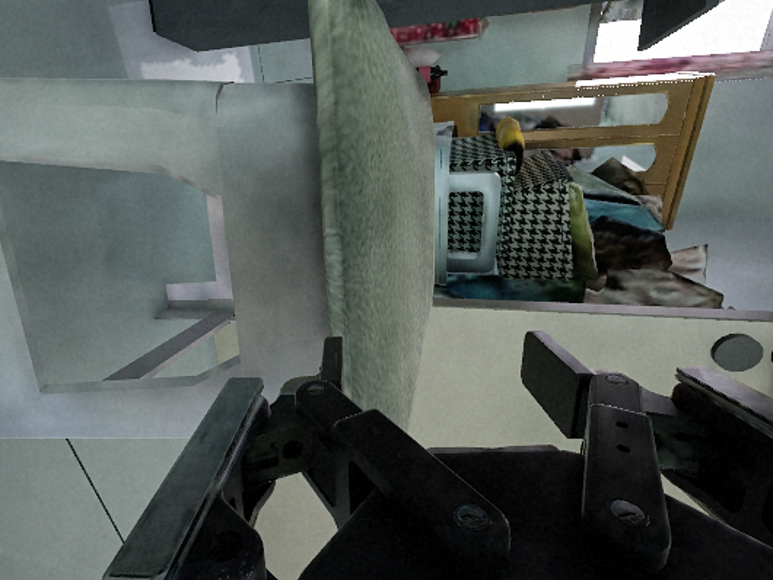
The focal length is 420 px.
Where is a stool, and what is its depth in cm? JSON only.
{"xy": [270, 311], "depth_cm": 29.5}
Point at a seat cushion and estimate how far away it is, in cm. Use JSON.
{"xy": [356, 166], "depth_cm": 21.6}
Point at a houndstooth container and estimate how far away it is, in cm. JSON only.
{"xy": [533, 247], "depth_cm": 109.0}
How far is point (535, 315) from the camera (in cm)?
67.9
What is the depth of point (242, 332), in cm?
30.4
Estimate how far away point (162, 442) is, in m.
0.732
